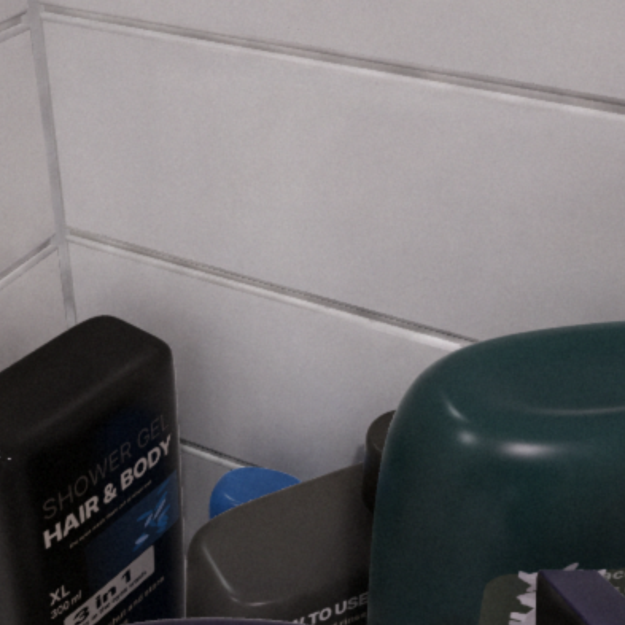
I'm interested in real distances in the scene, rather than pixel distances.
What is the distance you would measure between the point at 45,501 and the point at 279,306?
8.8cm

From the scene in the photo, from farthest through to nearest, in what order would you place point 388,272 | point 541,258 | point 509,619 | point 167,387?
point 167,387, point 388,272, point 541,258, point 509,619

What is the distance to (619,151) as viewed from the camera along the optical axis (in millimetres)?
241

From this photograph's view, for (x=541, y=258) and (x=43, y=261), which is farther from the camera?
(x=43, y=261)

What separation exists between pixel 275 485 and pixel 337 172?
0.101 metres

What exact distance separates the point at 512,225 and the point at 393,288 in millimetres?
41

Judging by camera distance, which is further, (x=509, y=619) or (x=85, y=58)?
(x=85, y=58)

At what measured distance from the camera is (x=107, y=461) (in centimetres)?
29.3

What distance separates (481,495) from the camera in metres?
0.184

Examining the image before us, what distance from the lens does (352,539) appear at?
0.914 feet

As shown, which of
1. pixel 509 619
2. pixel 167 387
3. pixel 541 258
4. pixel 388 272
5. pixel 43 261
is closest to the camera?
pixel 509 619

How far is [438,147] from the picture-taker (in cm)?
26.1

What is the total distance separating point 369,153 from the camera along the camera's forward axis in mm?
270

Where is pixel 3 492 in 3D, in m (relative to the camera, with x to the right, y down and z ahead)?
(-0.081, 0.047, 0.268)

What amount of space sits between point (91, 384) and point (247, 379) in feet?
0.189

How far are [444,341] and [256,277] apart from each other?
59mm

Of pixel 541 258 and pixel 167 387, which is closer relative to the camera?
pixel 541 258

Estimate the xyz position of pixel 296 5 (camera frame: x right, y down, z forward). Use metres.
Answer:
(-0.004, -0.077, 0.259)

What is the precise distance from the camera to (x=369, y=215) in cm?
28.0

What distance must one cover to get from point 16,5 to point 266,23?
0.078m

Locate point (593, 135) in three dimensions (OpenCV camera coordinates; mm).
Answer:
(65, -41, 242)

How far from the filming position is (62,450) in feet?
0.903

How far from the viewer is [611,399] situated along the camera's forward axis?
19.4cm
